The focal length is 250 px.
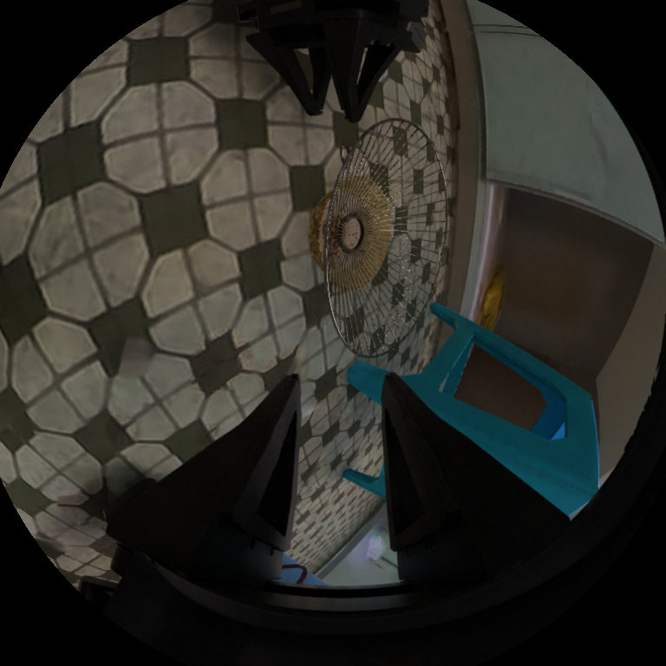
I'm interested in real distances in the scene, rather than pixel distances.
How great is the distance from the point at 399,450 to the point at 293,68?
0.214 m

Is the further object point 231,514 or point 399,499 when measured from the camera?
point 399,499

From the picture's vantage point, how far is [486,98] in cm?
26.6

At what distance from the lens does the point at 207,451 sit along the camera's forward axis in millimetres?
48

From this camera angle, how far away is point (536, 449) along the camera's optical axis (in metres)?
0.245

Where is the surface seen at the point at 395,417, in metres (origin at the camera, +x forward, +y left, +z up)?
(0.072, -0.019, -0.026)

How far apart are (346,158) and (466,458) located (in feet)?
0.458

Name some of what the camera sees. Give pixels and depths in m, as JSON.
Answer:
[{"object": "wire fan guard", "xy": [349, 152], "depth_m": 0.110}, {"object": "yellow plastic bag", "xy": [489, 312], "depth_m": 0.667}]

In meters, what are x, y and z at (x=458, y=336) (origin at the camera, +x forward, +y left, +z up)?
(0.463, -0.254, -0.008)

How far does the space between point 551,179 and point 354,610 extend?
1.932ft

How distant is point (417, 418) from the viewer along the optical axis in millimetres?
61

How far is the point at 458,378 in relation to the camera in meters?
0.597

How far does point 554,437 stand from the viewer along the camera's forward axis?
403 mm

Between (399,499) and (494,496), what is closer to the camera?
(494,496)

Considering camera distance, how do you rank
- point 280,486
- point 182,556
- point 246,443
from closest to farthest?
point 182,556 → point 246,443 → point 280,486

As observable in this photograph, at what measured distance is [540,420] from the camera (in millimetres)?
437

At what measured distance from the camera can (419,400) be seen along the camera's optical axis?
7.1cm

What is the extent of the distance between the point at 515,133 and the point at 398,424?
0.568m
